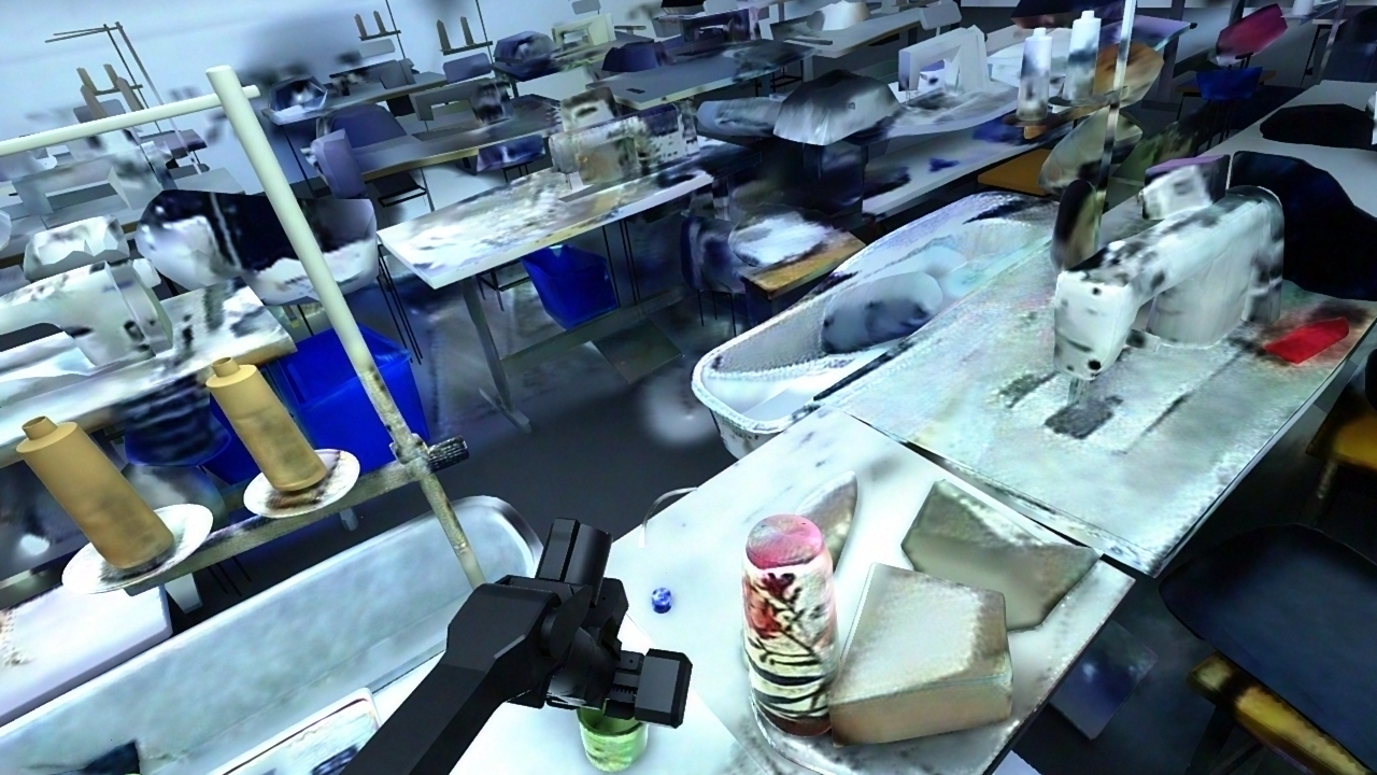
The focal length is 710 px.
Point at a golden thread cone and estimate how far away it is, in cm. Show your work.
Pixel: (257, 411)
Edges: (217, 360), (306, 487)
Apparent size = √((306 - 217)² + (487 - 360)²) = 155 px
True size ≈ 13.1 cm
Depth = focal length · true size / apparent size = 710 · 13.1 / 155 = 60.0 cm
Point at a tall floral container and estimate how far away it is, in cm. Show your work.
Pixel: (771, 635)
Edges: (742, 630), (837, 621)
Apparent size = √((837 - 742)² + (630 - 621)²) = 95 px
True size ≈ 9.0 cm
Depth = focal length · true size / apparent size = 710 · 9.0 / 95 = 67.3 cm
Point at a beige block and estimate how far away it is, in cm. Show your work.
Pixel: (903, 672)
Edges: (908, 569), (924, 736)
Apparent size = √((924 - 908)² + (736 - 569)²) = 168 px
True size ≈ 17.1 cm
Depth = focal length · true size / apparent size = 710 · 17.1 / 168 = 72.3 cm
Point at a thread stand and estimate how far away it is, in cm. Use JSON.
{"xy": [269, 508], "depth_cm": 63.3}
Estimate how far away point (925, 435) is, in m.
1.091
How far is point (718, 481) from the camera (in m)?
1.067
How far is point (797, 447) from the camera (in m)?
1.109
